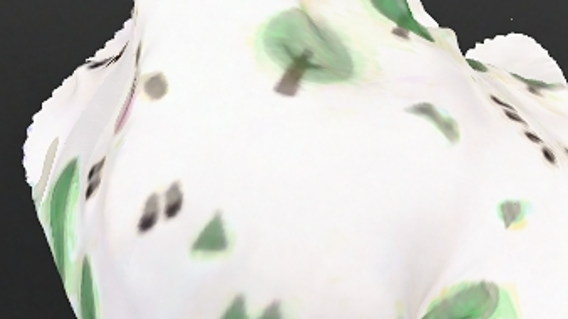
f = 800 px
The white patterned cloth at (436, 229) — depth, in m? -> 0.089 m.
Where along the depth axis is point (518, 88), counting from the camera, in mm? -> 145 mm.
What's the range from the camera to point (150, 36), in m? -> 0.104 m.
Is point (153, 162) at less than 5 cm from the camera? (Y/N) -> N.
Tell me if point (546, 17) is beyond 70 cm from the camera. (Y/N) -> N.
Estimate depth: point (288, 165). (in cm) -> 8.5 cm.
